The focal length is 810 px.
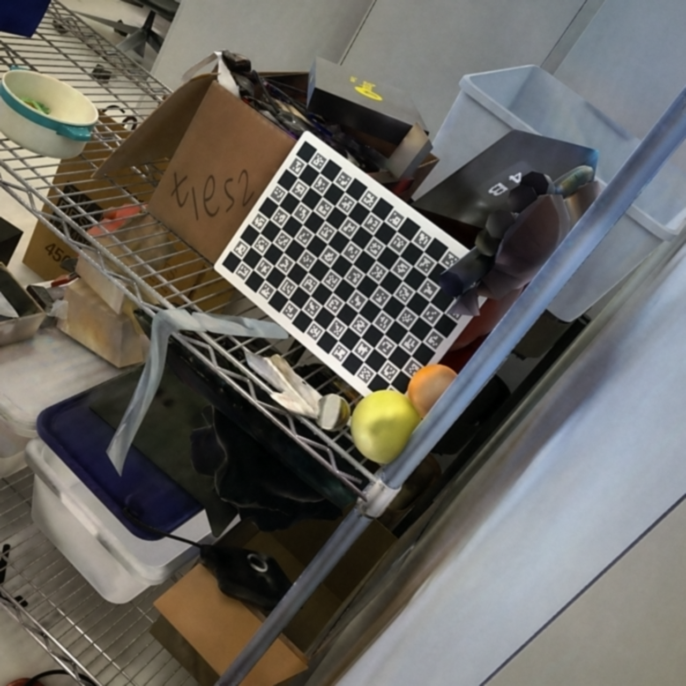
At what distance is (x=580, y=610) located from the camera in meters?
0.332

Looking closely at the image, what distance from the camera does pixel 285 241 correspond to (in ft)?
3.153

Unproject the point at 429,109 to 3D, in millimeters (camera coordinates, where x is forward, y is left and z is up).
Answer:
(1915, -204, 555)

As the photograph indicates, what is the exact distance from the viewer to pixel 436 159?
1227 mm

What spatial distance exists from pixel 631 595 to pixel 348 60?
6.069 feet

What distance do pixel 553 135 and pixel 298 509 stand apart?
93.7 cm

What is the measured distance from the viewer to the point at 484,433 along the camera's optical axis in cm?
170.5

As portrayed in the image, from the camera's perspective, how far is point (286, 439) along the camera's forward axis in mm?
1114

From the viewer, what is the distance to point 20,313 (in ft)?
4.454

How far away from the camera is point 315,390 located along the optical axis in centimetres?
94.7

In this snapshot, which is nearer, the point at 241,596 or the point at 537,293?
the point at 537,293

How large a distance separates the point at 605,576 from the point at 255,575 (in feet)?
3.010

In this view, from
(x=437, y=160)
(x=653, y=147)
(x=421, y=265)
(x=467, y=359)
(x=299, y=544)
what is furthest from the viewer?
(x=299, y=544)

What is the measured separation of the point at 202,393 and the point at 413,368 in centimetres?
36.5

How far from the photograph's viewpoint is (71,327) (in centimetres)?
146.2

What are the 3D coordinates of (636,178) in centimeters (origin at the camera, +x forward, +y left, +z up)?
(69.2, -25.3, 14.2)

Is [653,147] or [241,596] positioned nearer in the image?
[653,147]
